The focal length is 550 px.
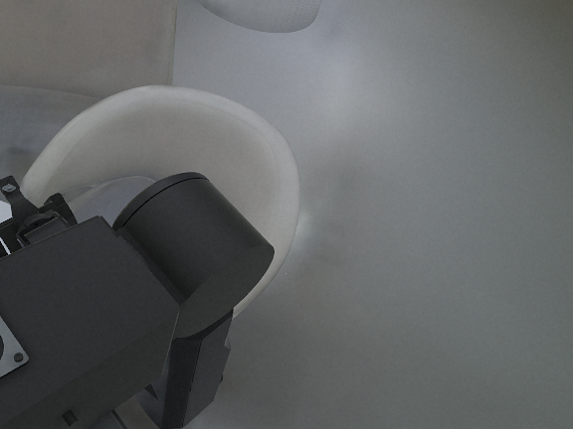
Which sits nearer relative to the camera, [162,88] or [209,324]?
[209,324]

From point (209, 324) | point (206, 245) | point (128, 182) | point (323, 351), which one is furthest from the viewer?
point (323, 351)

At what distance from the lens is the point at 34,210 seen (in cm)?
94.0

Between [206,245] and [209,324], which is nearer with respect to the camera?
[206,245]

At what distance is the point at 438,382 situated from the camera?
2095mm

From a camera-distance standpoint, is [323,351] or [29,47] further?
[323,351]

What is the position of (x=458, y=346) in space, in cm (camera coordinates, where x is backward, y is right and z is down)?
(-223.1, 70.2, 53.9)

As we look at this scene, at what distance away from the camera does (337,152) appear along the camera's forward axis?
9.146 ft

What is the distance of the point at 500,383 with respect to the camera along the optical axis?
217.2 cm

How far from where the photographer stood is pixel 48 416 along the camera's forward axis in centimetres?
37.4

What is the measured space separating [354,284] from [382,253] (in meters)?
0.24

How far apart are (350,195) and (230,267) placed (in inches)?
85.94

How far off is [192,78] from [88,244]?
253.7 cm

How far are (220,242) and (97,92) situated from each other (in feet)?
5.21

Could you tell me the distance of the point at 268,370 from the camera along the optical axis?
193.2cm

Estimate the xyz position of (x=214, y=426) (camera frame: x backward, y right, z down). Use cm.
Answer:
(-176.1, -23.1, 68.2)

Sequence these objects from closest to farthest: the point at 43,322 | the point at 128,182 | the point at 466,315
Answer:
the point at 43,322
the point at 128,182
the point at 466,315

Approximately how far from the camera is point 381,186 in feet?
8.92

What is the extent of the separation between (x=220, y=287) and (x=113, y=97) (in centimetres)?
119.5

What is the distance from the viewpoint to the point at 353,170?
107.69 inches

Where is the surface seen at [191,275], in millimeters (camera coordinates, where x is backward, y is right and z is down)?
(-450, -78, 50)

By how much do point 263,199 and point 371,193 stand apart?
1213 millimetres

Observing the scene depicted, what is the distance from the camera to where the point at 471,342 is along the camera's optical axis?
226.2 cm
